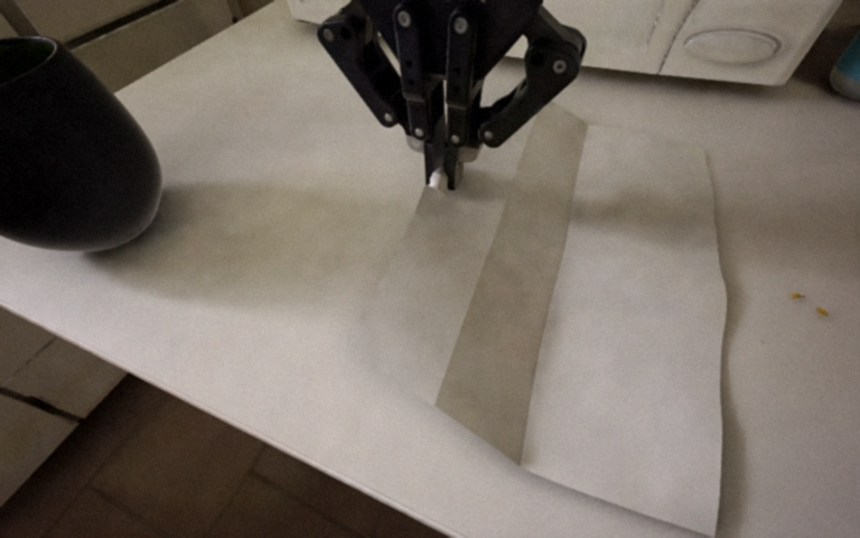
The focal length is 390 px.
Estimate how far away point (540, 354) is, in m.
0.207
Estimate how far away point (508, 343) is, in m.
0.202
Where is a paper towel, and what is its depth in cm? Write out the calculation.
Location: (583, 369)
Edges: (404, 235), (721, 348)
Size in the image = sqrt((721 - 404)**2 + (348 - 235)**2) = 337 px
True size ~ 17.9 cm
Distance from the camera = focal length * true size / size in the image = 390 * 17.9 / 337 = 20.7 cm
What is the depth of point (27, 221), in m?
0.215
